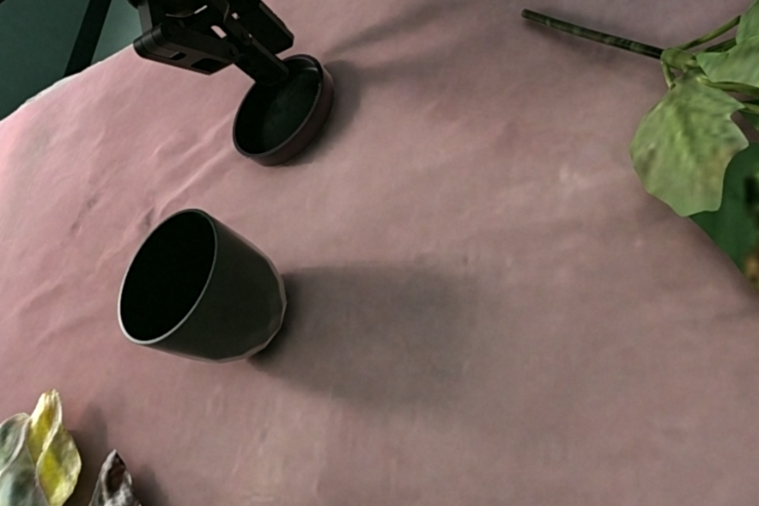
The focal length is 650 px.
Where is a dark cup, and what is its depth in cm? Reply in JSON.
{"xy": [172, 275], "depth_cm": 38.4}
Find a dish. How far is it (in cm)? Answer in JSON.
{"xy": [295, 120], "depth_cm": 44.5}
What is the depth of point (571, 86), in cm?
32.9
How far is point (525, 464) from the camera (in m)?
0.266
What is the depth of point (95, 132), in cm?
63.4
